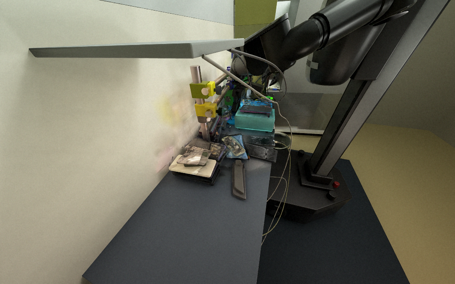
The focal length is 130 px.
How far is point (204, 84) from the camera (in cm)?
44.1
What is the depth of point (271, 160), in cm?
55.3
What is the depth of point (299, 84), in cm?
155.5
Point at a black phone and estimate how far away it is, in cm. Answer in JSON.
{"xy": [247, 140], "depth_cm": 67.1}
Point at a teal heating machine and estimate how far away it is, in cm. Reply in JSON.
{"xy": [261, 123], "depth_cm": 69.7}
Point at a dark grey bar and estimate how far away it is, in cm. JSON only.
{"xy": [239, 177], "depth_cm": 48.2}
